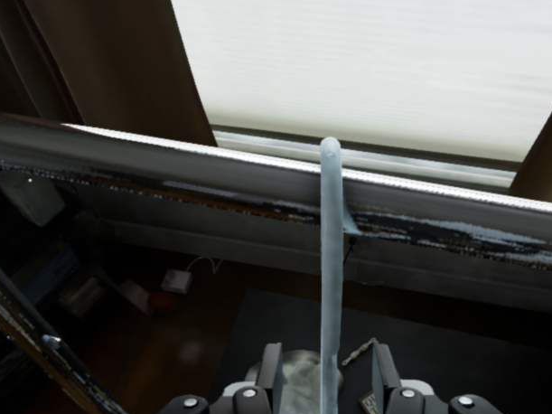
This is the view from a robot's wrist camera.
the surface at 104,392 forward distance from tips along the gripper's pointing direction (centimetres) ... 21
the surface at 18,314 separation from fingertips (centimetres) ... 23
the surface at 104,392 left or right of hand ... left
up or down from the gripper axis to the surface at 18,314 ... down
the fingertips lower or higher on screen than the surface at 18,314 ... lower
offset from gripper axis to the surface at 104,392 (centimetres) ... 20 left / 14 down
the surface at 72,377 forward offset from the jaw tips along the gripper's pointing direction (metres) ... 0.17
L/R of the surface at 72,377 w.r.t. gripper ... left
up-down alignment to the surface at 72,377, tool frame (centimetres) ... 10 down
